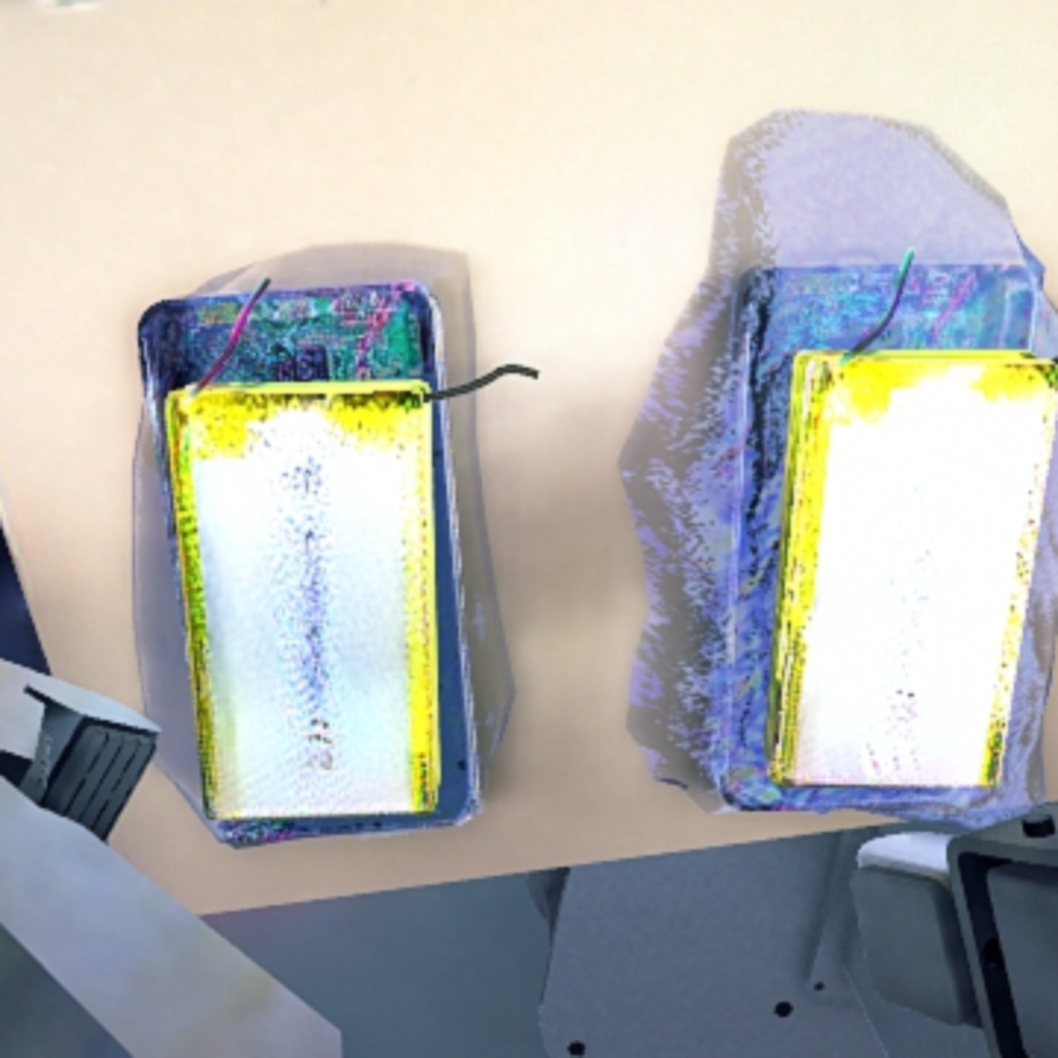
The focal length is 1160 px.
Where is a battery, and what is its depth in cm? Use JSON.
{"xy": [336, 627], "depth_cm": 28.3}
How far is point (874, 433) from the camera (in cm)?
27.4
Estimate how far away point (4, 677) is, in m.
0.13
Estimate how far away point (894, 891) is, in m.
0.16
